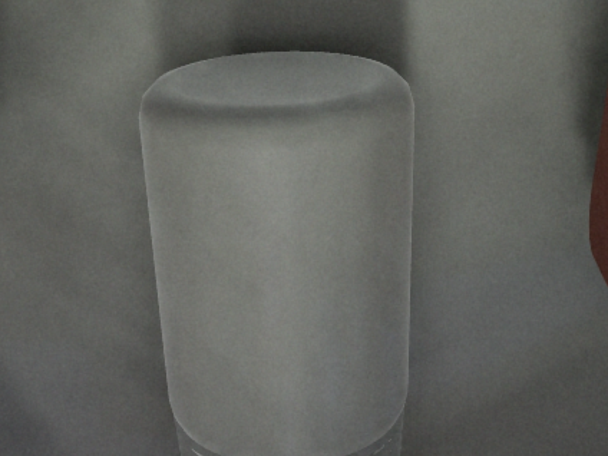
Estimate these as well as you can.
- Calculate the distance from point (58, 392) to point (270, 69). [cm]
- 7.8 centimetres
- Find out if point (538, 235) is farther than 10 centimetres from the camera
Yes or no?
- yes
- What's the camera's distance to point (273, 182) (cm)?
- 14.5 centimetres
